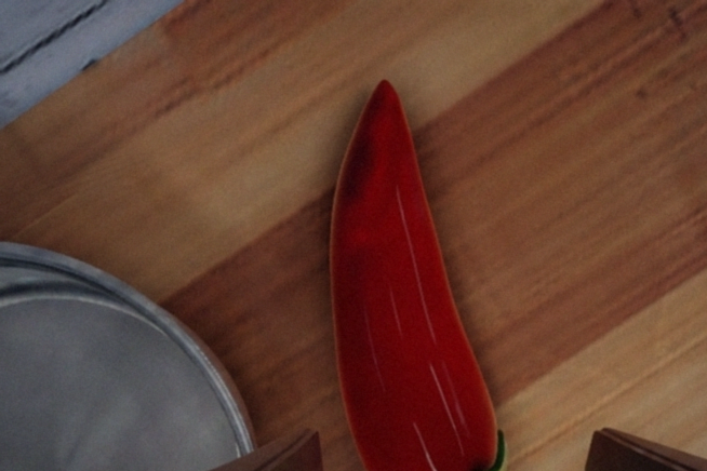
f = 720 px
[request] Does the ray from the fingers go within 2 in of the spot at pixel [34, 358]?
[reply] No
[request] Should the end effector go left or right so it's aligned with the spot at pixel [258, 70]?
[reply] Left
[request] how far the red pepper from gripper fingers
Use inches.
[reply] 0.6 in
